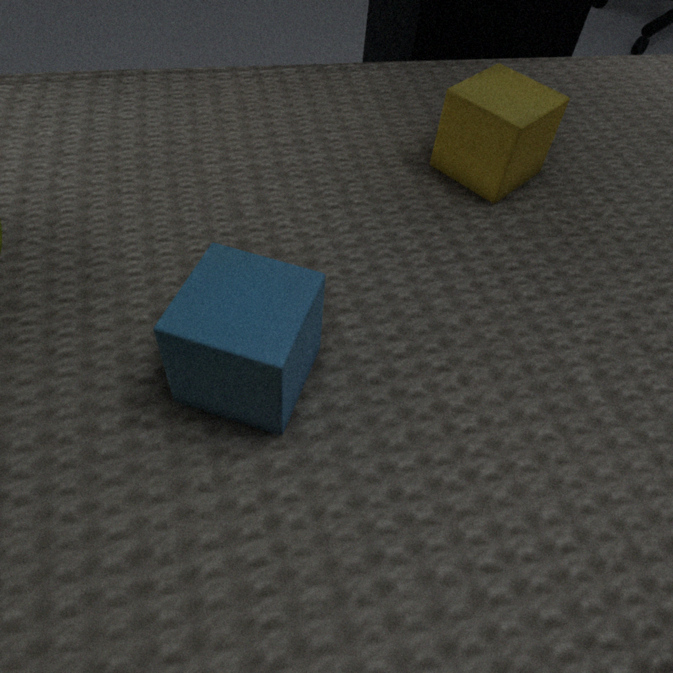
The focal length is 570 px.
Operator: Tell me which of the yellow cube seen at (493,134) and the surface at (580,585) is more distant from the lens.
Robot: yellow cube seen at (493,134)
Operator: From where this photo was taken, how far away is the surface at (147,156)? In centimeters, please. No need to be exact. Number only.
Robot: 25
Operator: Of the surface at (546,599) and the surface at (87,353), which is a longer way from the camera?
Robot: surface at (87,353)
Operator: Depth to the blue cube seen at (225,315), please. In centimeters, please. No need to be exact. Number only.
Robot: 15
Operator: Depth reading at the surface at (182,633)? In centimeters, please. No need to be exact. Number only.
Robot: 13
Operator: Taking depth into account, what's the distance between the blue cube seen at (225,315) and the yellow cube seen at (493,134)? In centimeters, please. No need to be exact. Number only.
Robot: 14
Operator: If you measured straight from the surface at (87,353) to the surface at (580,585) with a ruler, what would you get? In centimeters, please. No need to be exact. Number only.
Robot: 16
